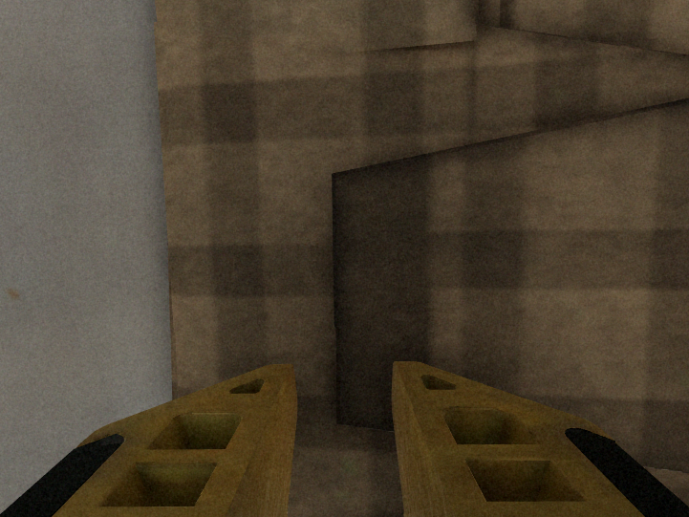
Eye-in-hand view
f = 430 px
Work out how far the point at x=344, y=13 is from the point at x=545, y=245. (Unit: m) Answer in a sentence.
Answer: Going straight from the point at x=344, y=13 to the point at x=545, y=245 covers 0.070 meters.
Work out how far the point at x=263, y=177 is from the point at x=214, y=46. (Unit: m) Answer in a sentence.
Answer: Going straight from the point at x=263, y=177 to the point at x=214, y=46 covers 0.034 meters.
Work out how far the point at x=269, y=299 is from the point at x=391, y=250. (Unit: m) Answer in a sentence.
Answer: Going straight from the point at x=269, y=299 to the point at x=391, y=250 covers 0.034 meters.
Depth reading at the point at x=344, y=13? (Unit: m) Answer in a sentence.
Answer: The distance from the camera to the point at x=344, y=13 is 0.100 meters.
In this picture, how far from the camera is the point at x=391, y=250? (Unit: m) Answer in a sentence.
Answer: The depth of the point at x=391, y=250 is 0.103 meters.
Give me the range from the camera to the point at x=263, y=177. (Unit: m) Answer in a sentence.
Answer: The depth at the point at x=263, y=177 is 0.109 meters.
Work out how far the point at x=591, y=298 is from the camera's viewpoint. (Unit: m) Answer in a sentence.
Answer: The z-distance from the camera to the point at x=591, y=298 is 0.099 meters.
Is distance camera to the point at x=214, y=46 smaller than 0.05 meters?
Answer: nope
